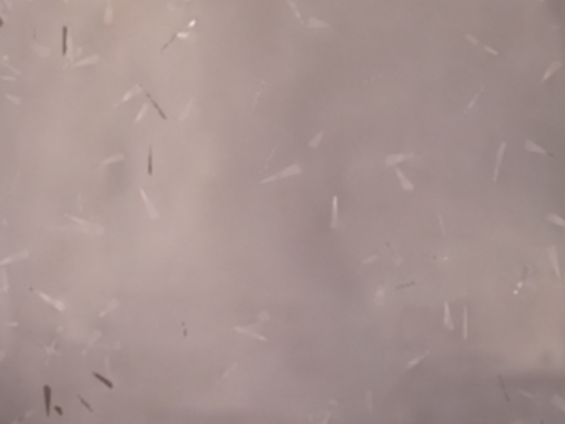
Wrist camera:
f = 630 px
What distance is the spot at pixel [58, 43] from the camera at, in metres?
0.032m
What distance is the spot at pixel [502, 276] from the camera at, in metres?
0.029m
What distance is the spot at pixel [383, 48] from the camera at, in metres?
0.028m
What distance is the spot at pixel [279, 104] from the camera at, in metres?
0.028m
